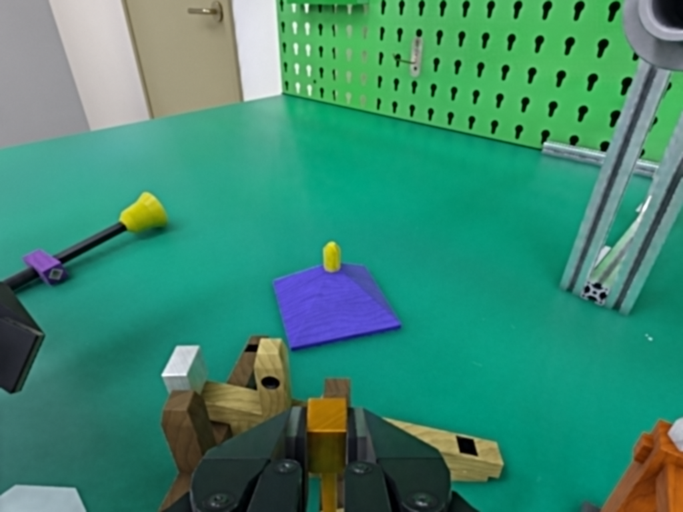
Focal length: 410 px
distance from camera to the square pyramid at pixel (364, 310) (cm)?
34.7
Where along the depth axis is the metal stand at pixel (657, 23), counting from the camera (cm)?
18.2
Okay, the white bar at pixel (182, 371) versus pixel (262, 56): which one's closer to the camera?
white bar at pixel (182, 371)
